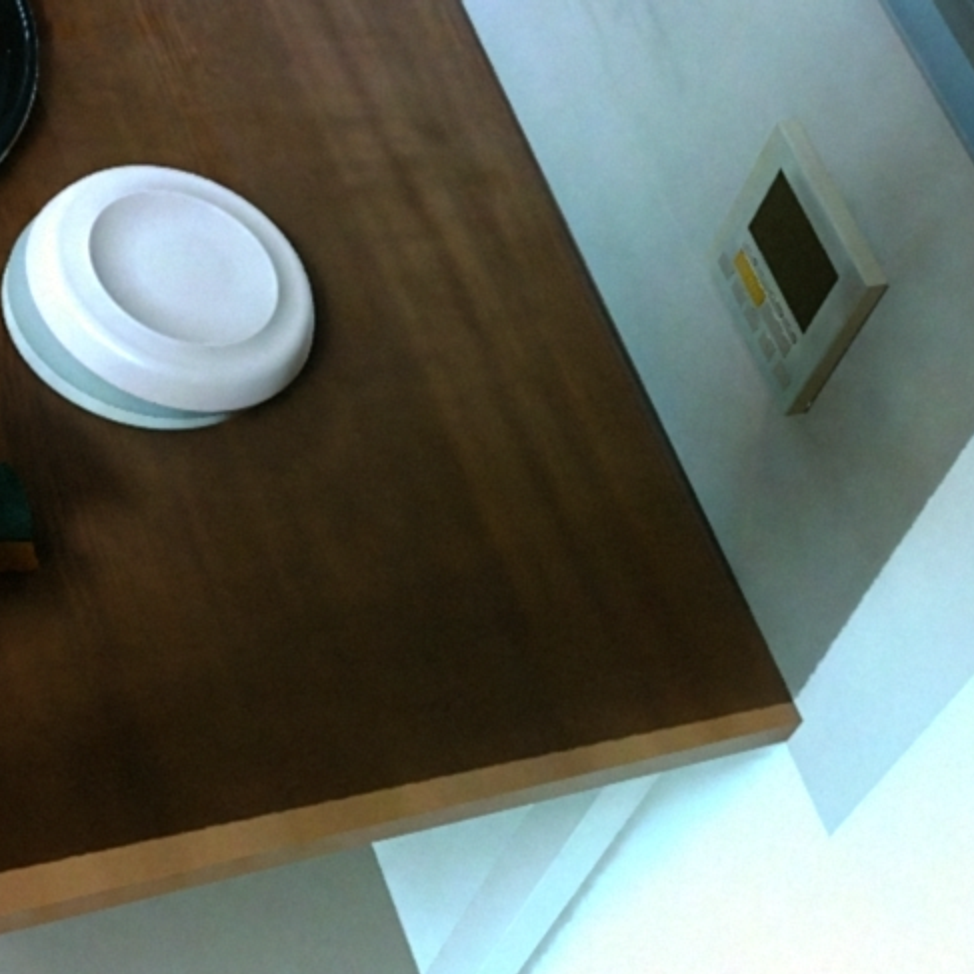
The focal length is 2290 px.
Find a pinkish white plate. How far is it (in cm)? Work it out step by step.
Pixel: (175, 305)
Endpoints: (36, 220), (307, 356)
Size in the image = sqrt((307 - 36)^2 + (356 - 220)^2) = 303 px
Actual size: about 18.2 cm
Depth = focal length * actual size / size in the image = 2290 * 18.2 / 303 = 137.6 cm
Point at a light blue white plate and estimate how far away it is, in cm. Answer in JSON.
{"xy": [77, 377], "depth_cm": 135.6}
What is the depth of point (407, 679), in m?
1.33
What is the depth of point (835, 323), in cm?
126.5
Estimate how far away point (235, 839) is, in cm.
124.3
